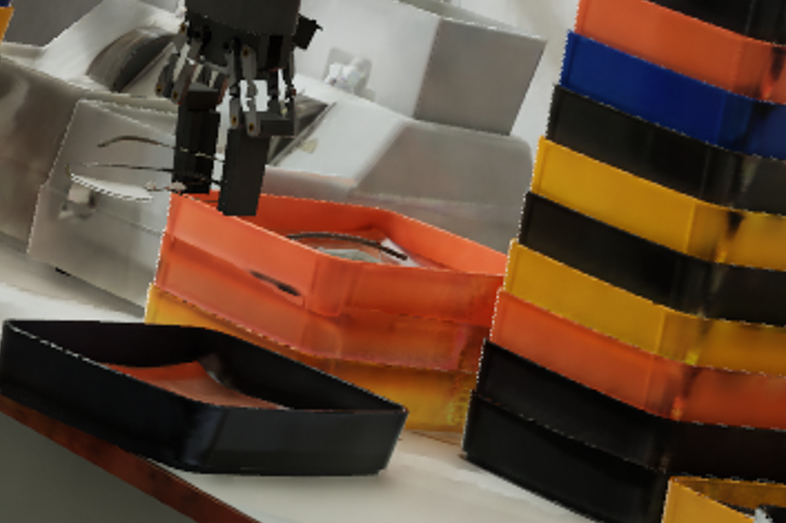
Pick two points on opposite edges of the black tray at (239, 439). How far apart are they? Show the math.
Actual size ≈ 26.2 cm
Edge pixels: (0, 334), (389, 463)
Size in pixels = √((389 - 0)² + (463 - 334)²) = 410 px
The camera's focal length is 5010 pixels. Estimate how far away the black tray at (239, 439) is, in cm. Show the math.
Distance from the camera = focal length × actual size / size in pixels = 5010 × 26.2 / 410 = 320.2 cm
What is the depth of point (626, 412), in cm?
317.4
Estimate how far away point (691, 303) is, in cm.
315.0
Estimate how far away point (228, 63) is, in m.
3.128
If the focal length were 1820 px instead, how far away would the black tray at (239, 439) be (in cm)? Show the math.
Distance from the camera = focal length × actual size / size in pixels = 1820 × 26.2 / 410 = 116.3 cm
